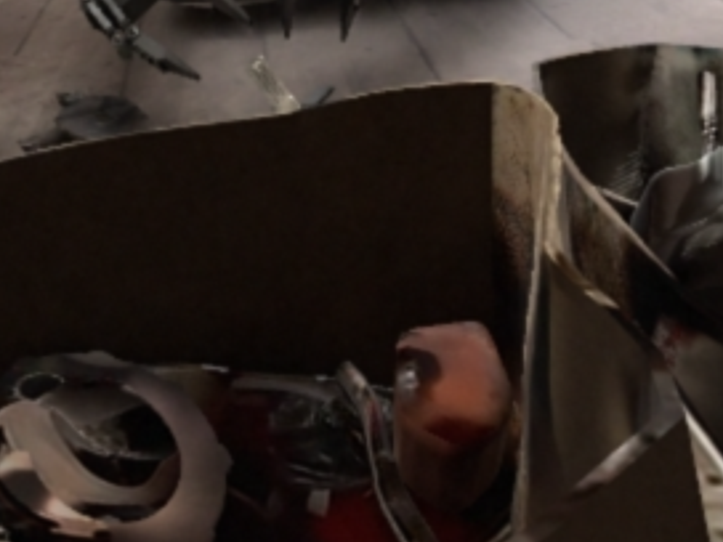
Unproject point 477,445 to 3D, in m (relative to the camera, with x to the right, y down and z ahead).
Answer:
(0.043, 0.067, 0.282)

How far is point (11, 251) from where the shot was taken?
31.6 cm

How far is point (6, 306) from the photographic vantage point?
32.7 cm

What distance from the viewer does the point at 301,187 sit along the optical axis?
0.321 meters

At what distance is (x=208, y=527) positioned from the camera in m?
0.287

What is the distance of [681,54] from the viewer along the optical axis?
0.410 m

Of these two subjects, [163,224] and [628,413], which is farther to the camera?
[163,224]

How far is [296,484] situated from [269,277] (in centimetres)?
9.5

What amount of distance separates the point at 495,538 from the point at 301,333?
0.425ft

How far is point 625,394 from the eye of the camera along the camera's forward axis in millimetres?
176

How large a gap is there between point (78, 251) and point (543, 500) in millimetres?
224

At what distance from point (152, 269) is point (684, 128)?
31.1cm

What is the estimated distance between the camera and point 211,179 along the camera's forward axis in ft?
1.038

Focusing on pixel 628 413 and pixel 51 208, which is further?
pixel 51 208

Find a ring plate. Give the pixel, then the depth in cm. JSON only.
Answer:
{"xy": [192, 437], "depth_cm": 32.1}

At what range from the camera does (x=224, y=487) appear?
12.00 inches

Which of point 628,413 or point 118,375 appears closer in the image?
point 628,413

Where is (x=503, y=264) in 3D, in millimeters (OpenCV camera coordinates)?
(64, -3, 342)
